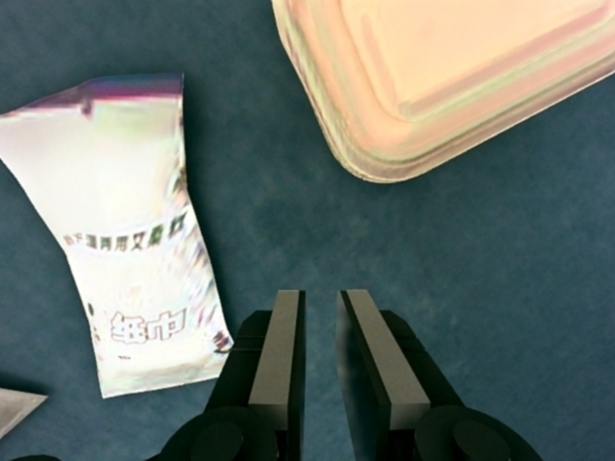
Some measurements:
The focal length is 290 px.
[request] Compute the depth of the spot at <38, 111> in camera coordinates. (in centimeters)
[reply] I'd estimate 16.7cm.
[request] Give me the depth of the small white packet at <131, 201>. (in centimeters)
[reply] Roughly 17.5cm.
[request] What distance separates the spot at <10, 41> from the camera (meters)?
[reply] Looks like 0.176m.
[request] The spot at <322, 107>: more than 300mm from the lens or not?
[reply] No
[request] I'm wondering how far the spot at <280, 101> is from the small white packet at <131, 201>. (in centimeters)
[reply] Just about 11.7cm.
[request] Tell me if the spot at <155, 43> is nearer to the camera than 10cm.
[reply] No
